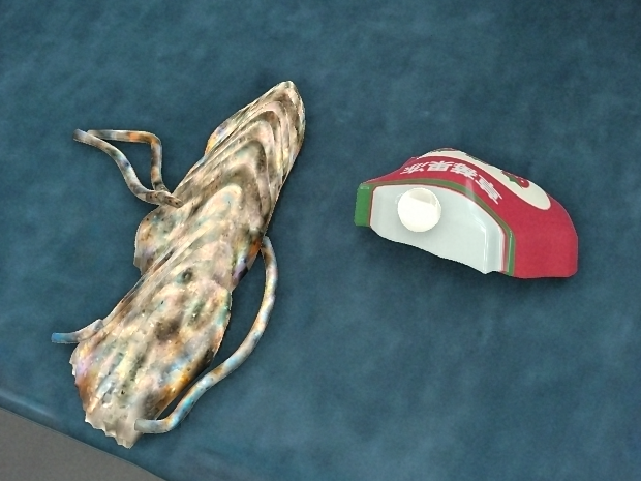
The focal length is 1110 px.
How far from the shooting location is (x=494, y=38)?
60.9 centimetres

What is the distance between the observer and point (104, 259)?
0.588 metres

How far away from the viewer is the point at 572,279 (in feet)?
1.774

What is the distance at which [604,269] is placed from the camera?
0.540m

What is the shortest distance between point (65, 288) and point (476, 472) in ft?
0.768

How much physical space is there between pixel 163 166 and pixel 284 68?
0.287 feet

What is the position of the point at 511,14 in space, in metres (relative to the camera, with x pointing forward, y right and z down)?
(0.614, 0.106, -0.125)

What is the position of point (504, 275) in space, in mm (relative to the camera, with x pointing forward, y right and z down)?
(547, 91, 17)

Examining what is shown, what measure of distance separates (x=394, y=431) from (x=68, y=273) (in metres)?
0.195

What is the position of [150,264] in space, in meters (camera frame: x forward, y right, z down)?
(0.572, -0.088, 0.012)

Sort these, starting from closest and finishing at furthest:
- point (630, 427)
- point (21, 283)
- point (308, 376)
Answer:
point (630, 427) < point (308, 376) < point (21, 283)

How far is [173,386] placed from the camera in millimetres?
543

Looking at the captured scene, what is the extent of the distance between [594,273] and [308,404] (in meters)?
0.153

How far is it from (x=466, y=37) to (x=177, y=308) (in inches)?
8.70

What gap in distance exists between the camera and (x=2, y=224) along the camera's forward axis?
0.608m

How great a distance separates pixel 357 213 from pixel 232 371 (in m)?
0.100

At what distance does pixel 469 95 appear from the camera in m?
0.596

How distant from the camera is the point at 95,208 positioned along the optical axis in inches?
23.74

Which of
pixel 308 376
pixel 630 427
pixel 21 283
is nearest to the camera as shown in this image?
pixel 630 427

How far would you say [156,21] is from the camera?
653 millimetres

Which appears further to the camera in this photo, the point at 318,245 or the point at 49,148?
the point at 49,148

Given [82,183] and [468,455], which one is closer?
[468,455]

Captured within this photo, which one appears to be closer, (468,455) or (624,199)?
(468,455)
